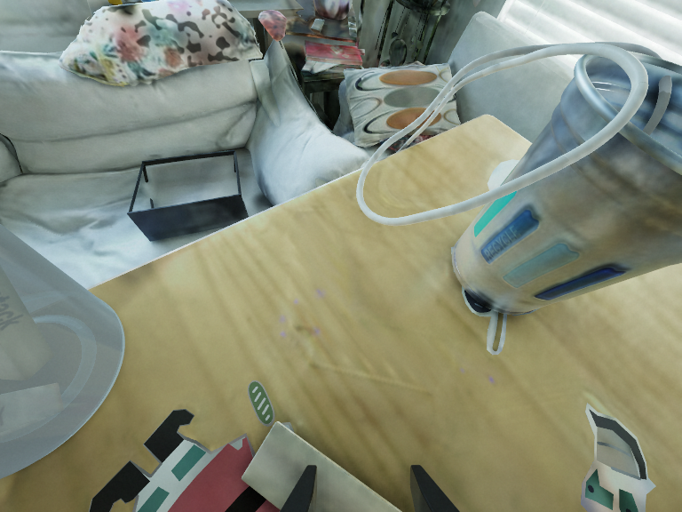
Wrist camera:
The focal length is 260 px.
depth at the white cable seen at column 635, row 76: 3.4 in
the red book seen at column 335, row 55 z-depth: 44.7 in
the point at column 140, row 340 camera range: 5.6 in
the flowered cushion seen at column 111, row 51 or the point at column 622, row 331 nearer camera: The point at column 622, row 331
